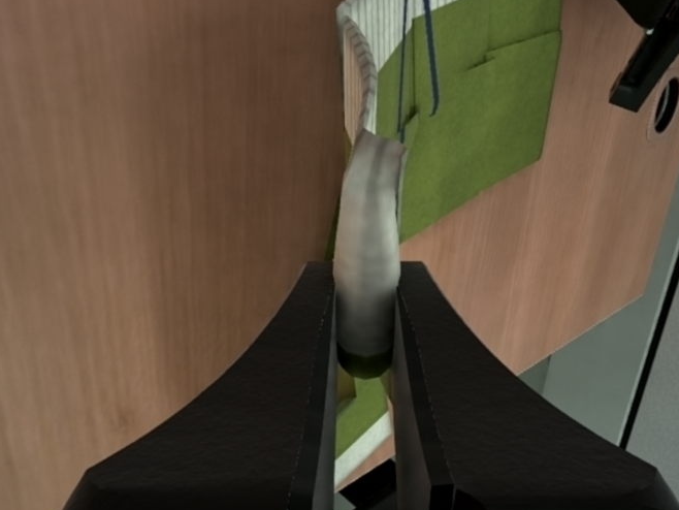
Is pixel (x=643, y=2) less than 130 mm out from the lens? Write 1 for yes and 0 for no. 0
Compute the depth of pixel (x=239, y=463) in camera coordinates. In millimetres, please. Digits only. 61
Can you tell how far pixel (x=303, y=485) is from the camera, in millimetres? Digits only. 56
What's the depth of pixel (x=57, y=11) in this frame, in millimetres? Digits only. 188
Measure how far pixel (x=367, y=241) and pixel (x=643, y=2) are from each other. In millimetres, please. Digits only. 291
Could you check which is nearer to the camera, pixel (x=520, y=57) or pixel (x=367, y=241)? pixel (x=367, y=241)
